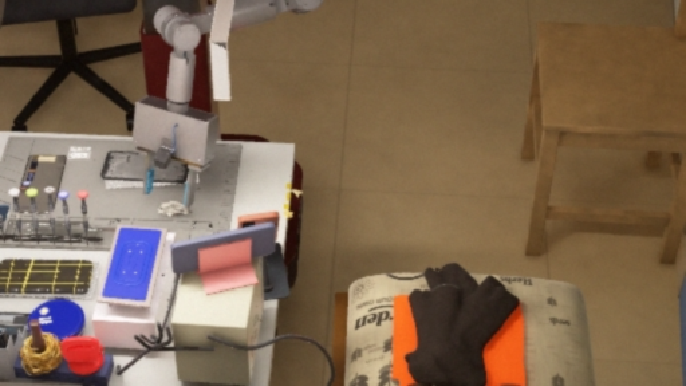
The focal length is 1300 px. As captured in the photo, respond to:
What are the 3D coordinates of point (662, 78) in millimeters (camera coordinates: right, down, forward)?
(799, -286, 3258)

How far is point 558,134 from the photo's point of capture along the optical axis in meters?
3.146

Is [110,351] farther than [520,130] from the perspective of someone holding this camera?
No

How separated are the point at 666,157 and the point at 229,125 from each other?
126.4 centimetres

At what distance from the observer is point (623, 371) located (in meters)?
3.162

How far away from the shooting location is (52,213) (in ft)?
7.503

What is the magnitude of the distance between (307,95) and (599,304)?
3.690 ft

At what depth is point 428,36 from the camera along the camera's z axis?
4137mm

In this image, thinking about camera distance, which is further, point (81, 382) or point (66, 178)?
point (66, 178)

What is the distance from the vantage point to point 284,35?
13.557 feet

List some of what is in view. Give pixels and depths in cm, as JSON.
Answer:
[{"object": "wooden chair", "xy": [596, 65], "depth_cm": 329.4}, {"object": "black rectangular slab", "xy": [71, 274], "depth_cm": 225.8}, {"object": "bench power supply", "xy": [190, 314], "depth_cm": 202.4}, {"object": "black glove", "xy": [457, 333], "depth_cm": 214.8}, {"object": "office chair", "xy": [85, 8], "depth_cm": 347.2}]

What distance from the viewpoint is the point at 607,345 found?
3.223 meters

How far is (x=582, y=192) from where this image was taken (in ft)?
11.884

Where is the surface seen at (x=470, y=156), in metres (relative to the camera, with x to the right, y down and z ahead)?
(0.366, -0.105, 3.726)

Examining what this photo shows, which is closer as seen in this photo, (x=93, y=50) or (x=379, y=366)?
(x=379, y=366)

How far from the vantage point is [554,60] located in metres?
3.304

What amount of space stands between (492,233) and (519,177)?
243 mm

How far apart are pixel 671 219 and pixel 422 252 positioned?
2.118 feet
